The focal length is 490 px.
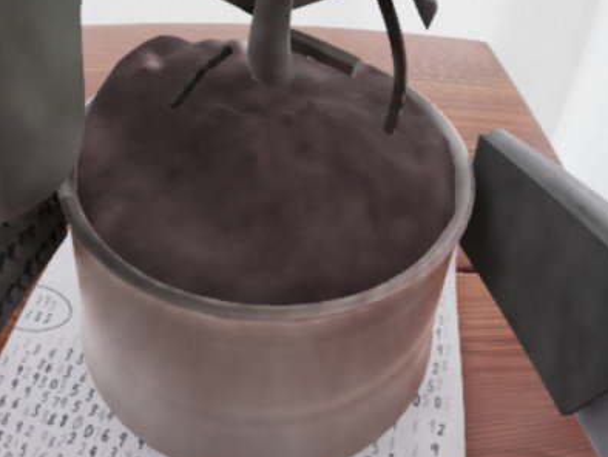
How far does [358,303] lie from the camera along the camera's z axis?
0.219ft

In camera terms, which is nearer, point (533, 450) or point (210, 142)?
point (210, 142)

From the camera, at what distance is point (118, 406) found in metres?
0.10

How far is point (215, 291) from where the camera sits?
71 mm

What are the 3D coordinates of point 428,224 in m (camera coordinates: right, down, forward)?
(0.021, 0.000, 0.081)

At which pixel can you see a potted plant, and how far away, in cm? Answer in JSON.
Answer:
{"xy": [221, 312], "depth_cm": 6.3}

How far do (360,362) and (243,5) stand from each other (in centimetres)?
6.0

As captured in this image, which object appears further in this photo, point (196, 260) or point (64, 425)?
point (64, 425)

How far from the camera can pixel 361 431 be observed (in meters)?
0.10

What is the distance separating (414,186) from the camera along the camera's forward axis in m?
0.08

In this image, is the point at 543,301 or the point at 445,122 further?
the point at 445,122

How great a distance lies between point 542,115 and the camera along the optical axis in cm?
35.5

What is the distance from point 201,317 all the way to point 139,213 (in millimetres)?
21

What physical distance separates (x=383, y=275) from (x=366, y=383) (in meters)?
0.02

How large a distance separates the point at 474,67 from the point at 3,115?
0.37m

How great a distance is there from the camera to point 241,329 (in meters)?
0.07

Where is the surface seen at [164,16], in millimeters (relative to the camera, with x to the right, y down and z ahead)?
(-146, -222, 464)

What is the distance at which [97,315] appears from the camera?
84 millimetres
